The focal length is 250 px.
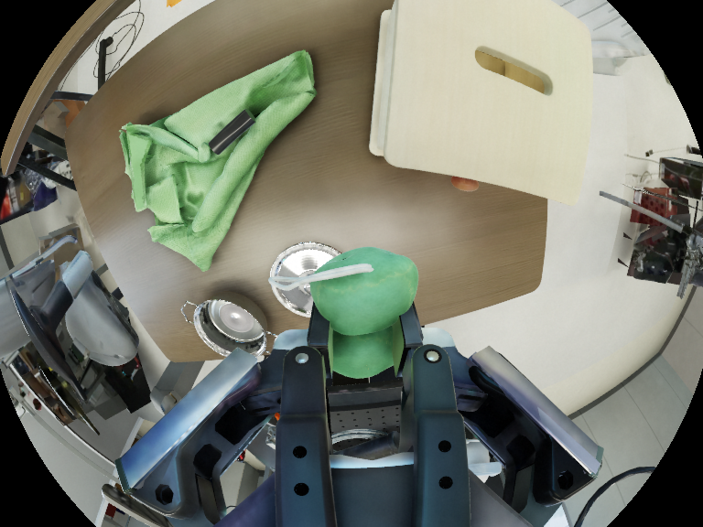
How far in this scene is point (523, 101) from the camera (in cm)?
10.1

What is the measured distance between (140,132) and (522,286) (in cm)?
49.1

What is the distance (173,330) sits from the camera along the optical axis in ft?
1.05

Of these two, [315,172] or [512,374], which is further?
[315,172]

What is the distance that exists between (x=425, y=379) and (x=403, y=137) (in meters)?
0.11

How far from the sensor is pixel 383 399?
379 millimetres

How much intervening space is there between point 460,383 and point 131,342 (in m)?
1.04

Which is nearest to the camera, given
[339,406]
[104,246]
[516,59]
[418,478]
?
[418,478]

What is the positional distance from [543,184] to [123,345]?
3.744ft

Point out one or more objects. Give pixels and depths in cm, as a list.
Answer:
- green cloth (215, 150): 18.4 cm
- grey office chair (102, 341): 61.5 cm
- wooden box (436, 56): 9.4 cm
- silver pot (247, 325): 30.7 cm

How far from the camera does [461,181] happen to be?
0.556 feet

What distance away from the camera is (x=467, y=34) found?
0.09 m

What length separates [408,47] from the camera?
92mm

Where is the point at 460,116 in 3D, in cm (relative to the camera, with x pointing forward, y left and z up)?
(10.9, -5.8, 7.7)

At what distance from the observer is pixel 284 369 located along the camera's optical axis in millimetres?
67

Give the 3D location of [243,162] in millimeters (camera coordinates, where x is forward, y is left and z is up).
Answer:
(202, 97, 92)

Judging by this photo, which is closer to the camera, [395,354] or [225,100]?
[395,354]

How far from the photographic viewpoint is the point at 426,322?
1.016 feet
